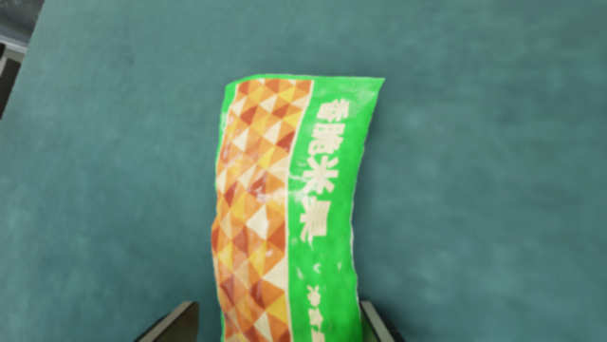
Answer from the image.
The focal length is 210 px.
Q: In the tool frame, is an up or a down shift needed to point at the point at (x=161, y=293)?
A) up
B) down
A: B
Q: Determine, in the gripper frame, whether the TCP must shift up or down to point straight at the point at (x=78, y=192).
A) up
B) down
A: A
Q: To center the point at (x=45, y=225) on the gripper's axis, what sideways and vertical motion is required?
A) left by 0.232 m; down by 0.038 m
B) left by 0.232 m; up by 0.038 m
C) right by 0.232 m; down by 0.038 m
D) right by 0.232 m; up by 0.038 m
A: B
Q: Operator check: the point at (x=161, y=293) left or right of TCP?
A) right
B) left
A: B
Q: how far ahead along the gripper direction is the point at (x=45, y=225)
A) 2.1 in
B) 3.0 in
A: B
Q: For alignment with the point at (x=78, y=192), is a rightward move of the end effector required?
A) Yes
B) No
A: B
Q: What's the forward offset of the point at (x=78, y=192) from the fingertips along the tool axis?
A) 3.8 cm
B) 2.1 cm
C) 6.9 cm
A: C
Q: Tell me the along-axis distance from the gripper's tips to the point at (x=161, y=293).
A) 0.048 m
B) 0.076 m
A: A
